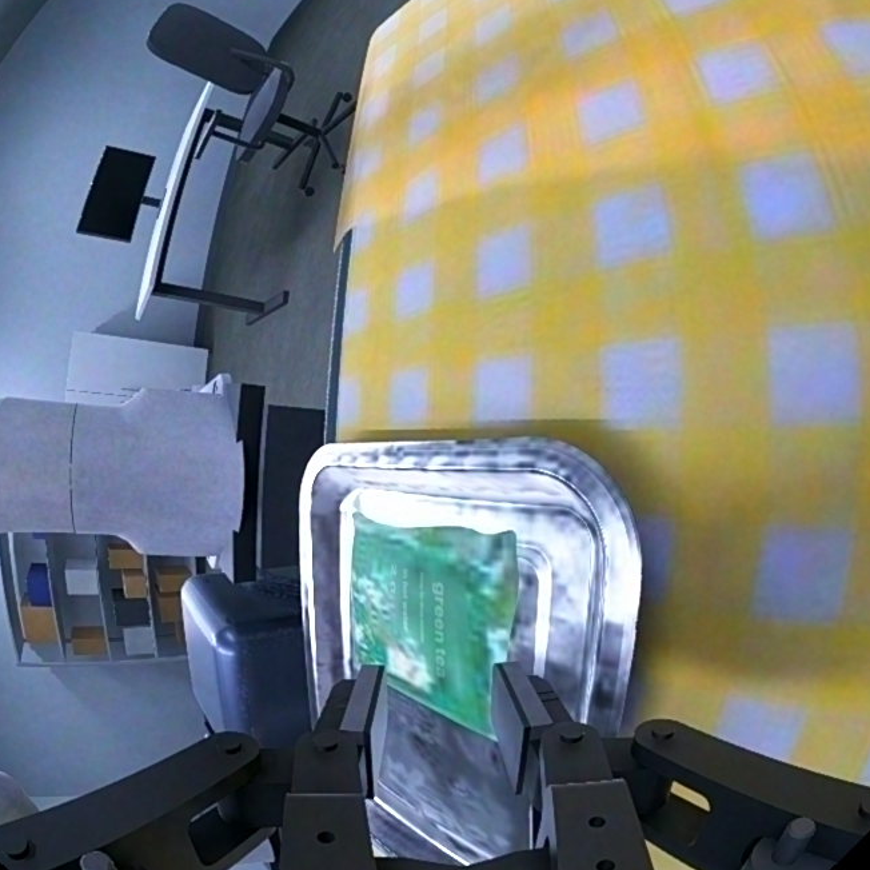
would 0.1 meters of forward travel leave the gripper short of the green flat packet
Return a boolean.
false
how much to nudge the hand left or right for the green flat packet
0.005 meters right
in my own camera frame should I move up or down so I'm pointing straight at the surface at column 503, row 275
up
What left-right shift would put the TCP in line with the surface at column 541, row 344?
0.037 meters right
Please say distance from gripper finger tip until the surface at column 442, row 354.
0.135 meters
Looking at the image, how far left or right of the fingertips is the surface at column 503, row 275?
0.027 meters right
How much does the wrist need to advance for the fingertips to be even with the surface at column 541, row 344?
0.034 meters
